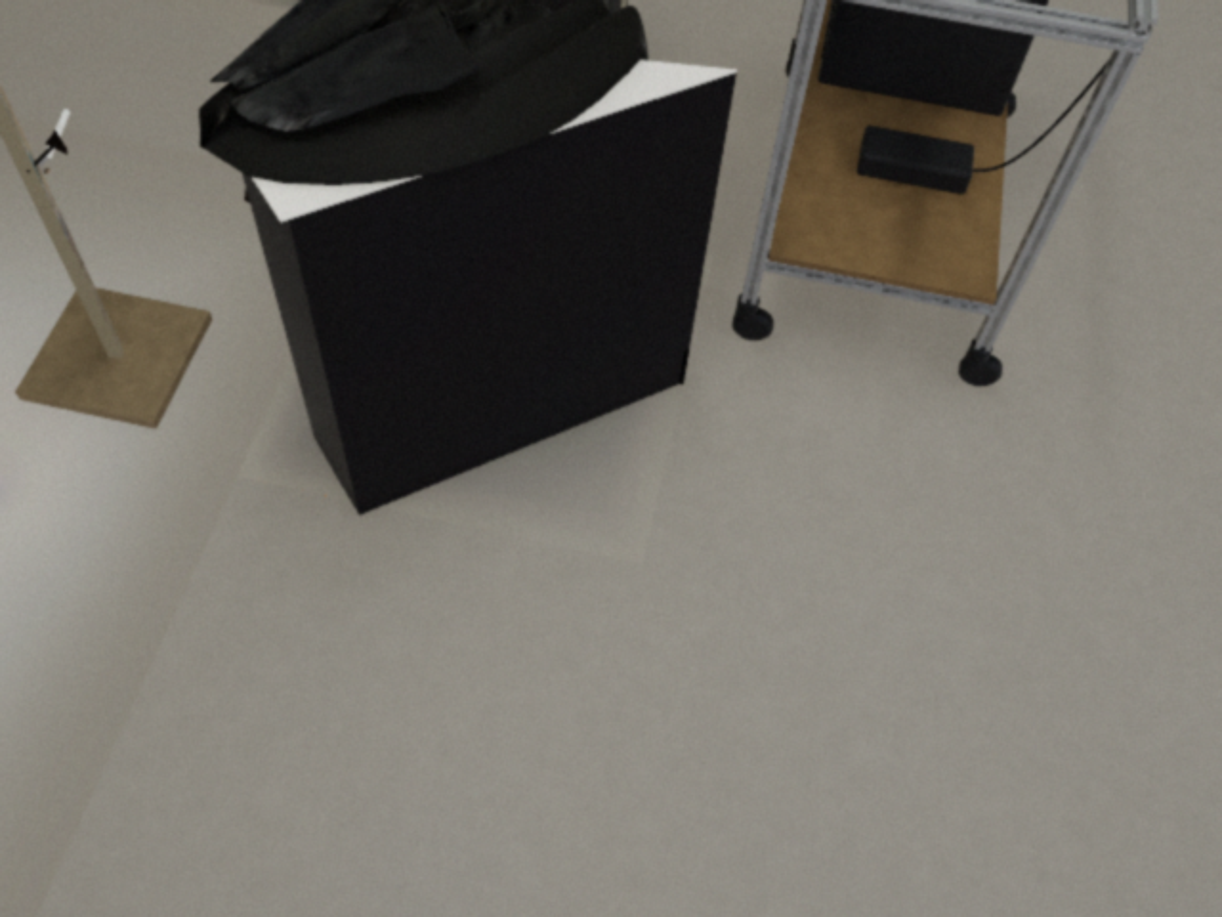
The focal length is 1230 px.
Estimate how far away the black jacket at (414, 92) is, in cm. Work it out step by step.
Real span: about 35.0 cm
Endpoints: (216, 92), (606, 92)
Apparent span = 606 - 216 = 390 px
Depth = focal length * real span / apparent span = 1230 * 35.0 / 390 = 110.4 cm
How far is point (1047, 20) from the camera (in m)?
1.156
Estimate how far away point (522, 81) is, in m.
1.096
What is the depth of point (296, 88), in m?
1.072
